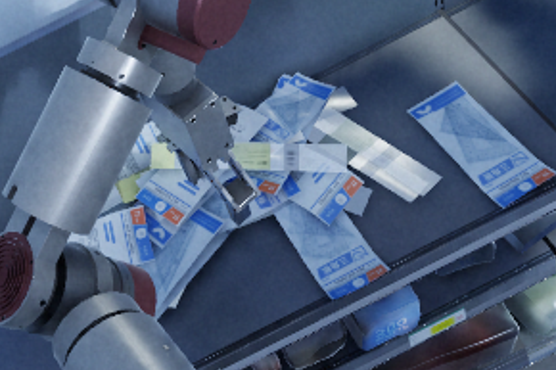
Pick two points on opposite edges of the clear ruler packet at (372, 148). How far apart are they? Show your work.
Actual size ≈ 17.0 cm
Endpoints: (324, 118), (432, 186)
Size in the image = sqrt((432 - 324)^2 + (186 - 118)^2) = 128 px
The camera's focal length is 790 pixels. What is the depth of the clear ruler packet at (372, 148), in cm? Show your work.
Distance = focal length * actual size / size in the image = 790 * 17.0 / 128 = 104.9 cm
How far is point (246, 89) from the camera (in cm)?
107.4
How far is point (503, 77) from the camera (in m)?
1.028
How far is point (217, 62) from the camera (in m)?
1.010
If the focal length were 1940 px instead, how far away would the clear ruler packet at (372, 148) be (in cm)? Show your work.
Distance = focal length * actual size / size in the image = 1940 * 17.0 / 128 = 257.7 cm
